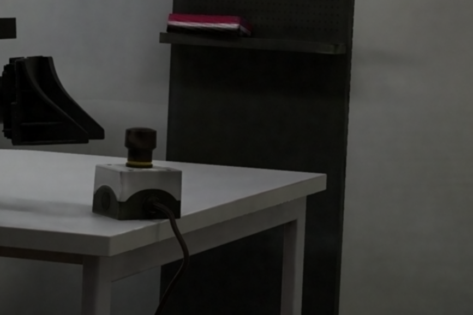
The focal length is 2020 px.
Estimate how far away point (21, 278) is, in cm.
346.3
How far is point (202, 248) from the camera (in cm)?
253.0
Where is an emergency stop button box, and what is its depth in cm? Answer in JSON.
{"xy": [115, 198], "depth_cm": 232.7}
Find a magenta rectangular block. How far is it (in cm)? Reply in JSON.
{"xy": [197, 27], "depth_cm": 325.7}
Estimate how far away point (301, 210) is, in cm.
291.1
